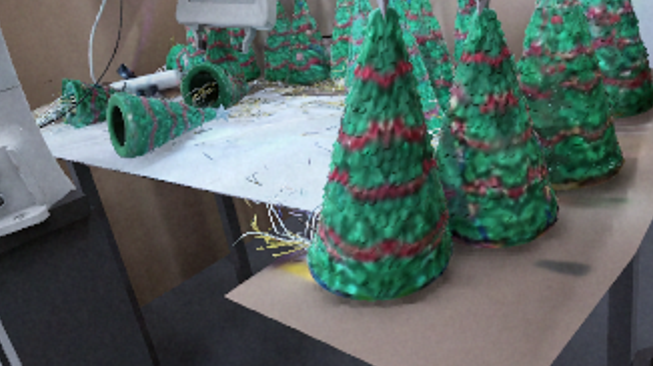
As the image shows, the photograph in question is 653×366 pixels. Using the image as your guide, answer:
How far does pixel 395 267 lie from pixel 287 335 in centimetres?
126.9

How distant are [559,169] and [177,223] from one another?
5.316ft

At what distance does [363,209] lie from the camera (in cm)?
34.3

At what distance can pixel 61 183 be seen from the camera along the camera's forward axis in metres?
0.634

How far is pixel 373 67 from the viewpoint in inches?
12.41

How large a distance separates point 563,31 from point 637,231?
167 millimetres

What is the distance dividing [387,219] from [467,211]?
0.295ft

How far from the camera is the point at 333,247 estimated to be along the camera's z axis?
0.366 m

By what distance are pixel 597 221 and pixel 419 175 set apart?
0.173 meters

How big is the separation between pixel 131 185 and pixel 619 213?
1.586 m

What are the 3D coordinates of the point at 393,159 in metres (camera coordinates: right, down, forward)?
(0.040, -0.015, 0.330)

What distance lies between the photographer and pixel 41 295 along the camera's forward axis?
24.15 inches

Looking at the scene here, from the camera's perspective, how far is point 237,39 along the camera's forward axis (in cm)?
123.6

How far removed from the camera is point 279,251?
204.6cm

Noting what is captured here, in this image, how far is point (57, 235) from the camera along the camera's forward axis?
616mm

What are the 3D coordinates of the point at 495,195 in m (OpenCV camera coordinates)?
(0.121, 0.008, 0.392)

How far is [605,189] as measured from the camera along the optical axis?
0.465 m

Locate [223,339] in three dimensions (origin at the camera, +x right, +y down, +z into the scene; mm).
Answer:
(-315, 464, 1585)
